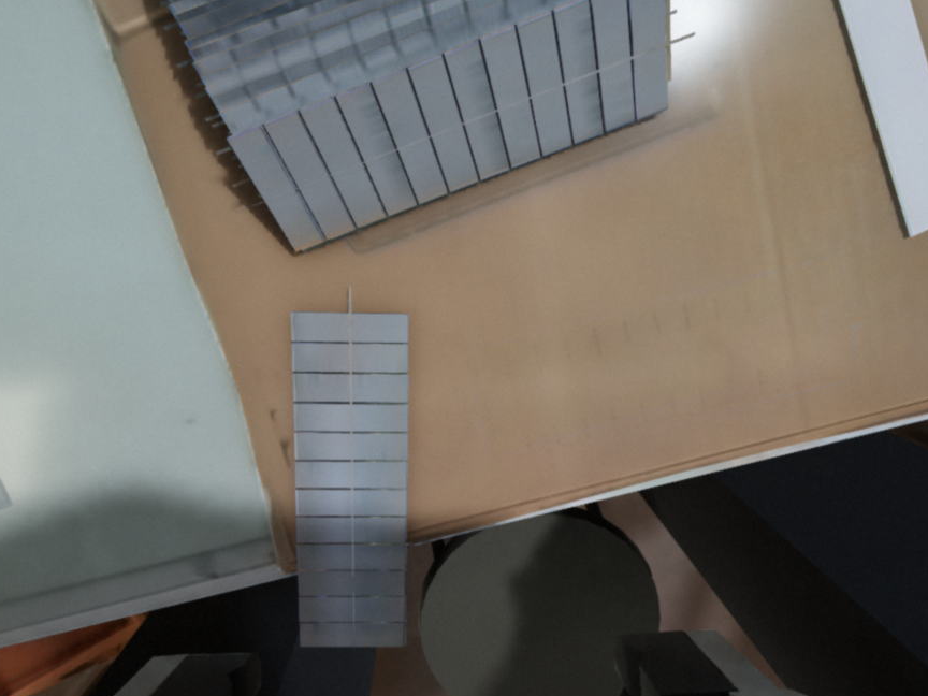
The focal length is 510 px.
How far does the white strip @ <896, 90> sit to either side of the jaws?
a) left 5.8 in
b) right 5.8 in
b) right 5.8 in
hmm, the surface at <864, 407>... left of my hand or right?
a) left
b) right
b) right
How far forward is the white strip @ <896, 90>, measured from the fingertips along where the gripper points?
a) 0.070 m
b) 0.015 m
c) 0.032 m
a) 0.070 m
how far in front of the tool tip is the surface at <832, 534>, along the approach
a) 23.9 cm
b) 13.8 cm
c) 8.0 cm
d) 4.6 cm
a) 23.9 cm
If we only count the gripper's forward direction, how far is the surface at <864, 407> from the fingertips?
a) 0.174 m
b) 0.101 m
b) 0.101 m
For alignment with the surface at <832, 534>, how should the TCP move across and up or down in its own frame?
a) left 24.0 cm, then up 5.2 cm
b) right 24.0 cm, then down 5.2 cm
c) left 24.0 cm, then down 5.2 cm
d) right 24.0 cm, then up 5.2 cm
b) right 24.0 cm, then down 5.2 cm
